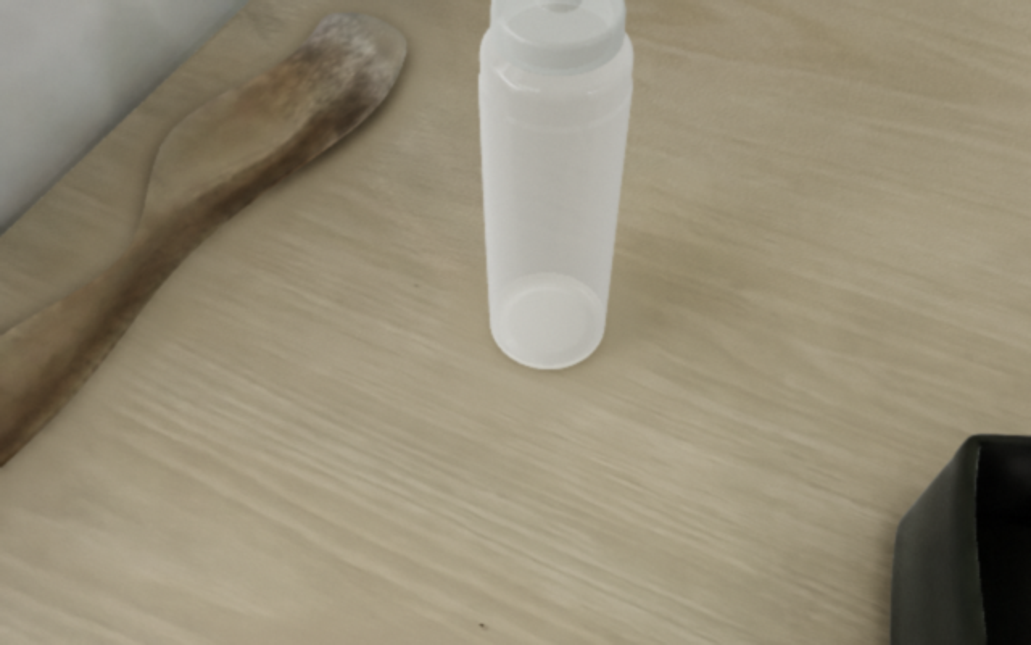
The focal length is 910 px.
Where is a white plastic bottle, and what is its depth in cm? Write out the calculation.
Location: (553, 257)
Opposite edges: (483, 198), (618, 201)
Size in pixels = √((618 − 483)² + (201 − 198)²) = 135 px
Physical size ≈ 4.9 cm
Depth = focal length × physical size ÷ size in pixels = 910 × 4.9 ÷ 135 = 33.0 cm
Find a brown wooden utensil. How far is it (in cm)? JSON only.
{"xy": [306, 104], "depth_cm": 48.4}
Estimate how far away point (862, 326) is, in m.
0.407
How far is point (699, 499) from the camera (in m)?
0.358
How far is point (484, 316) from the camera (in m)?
0.411
